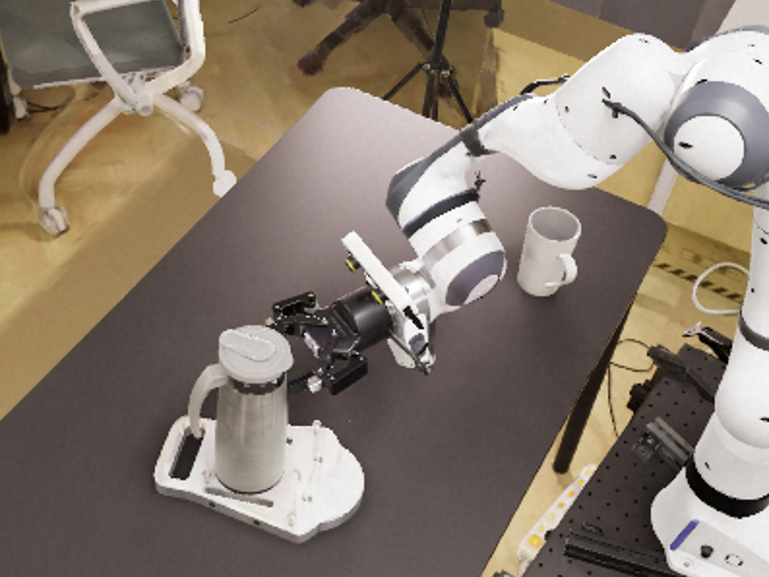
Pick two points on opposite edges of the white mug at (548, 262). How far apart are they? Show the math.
Physical size ≈ 14.3 cm
Edges: (543, 296), (559, 207)
Apparent size = √((559 - 543)² + (296 - 207)²) = 90 px
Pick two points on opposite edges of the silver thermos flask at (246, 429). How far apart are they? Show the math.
Physical size ≈ 12.0 cm
Edges: (192, 429), (286, 429)
Apparent size = 286 - 192 = 94 px
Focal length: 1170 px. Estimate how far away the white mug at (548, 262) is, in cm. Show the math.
Distance = focal length · physical size / apparent size = 1170 · 14.3 / 90 = 185.9 cm
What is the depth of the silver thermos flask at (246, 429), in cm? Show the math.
Distance = focal length · physical size / apparent size = 1170 · 12.0 / 94 = 149.4 cm
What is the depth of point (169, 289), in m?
1.821
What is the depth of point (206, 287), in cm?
183.4
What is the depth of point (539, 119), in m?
1.270
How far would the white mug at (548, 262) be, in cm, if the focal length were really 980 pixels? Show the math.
Distance = focal length · physical size / apparent size = 980 · 14.3 / 90 = 155.7 cm
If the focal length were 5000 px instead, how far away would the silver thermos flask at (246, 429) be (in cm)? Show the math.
Distance = focal length · physical size / apparent size = 5000 · 12.0 / 94 = 638.3 cm
